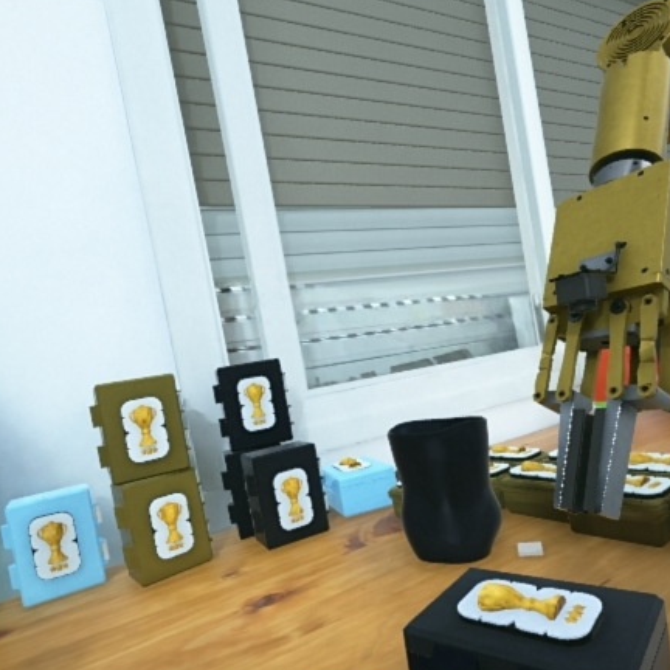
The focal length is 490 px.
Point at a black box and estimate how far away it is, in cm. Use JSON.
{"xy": [301, 514], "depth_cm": 63.4}
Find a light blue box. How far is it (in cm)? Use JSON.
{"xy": [36, 521], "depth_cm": 57.4}
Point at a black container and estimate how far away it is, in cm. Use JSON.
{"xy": [436, 497], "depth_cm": 49.0}
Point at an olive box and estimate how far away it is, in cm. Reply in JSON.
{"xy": [132, 422], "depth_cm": 57.9}
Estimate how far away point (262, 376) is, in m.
0.696
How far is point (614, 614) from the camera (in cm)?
26.5
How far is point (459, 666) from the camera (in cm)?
26.1
